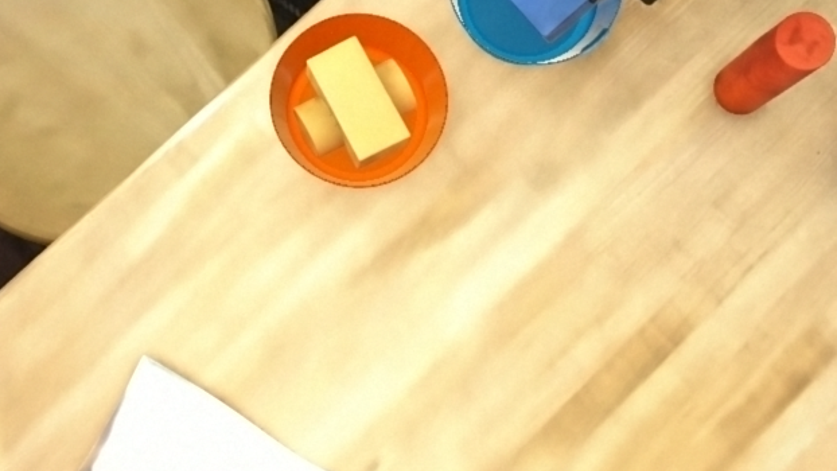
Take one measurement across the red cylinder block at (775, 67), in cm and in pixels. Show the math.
Physical size ~ 3.8 cm
Endpoints: (757, 39), (789, 87)
Apparent size = sqrt((789 - 757)**2 + (87 - 39)**2) = 58 px
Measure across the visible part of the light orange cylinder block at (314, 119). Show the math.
Physical size ~ 3.8 cm
Endpoints: (306, 102), (330, 151)
Apparent size = sqrt((330 - 306)**2 + (151 - 102)**2) = 55 px
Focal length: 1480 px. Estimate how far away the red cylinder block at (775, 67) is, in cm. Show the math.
Depth = focal length * physical size / apparent size = 1480 * 3.8 / 58 = 97.0 cm
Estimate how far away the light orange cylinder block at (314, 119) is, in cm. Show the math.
Depth = focal length * physical size / apparent size = 1480 * 3.8 / 55 = 102.3 cm
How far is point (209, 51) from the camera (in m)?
1.362
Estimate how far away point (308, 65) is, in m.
0.982
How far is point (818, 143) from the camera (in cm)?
103.5
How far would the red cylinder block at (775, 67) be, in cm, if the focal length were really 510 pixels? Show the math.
Depth = focal length * physical size / apparent size = 510 * 3.8 / 58 = 33.4 cm
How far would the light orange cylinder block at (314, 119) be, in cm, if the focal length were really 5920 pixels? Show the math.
Depth = focal length * physical size / apparent size = 5920 * 3.8 / 55 = 409.0 cm
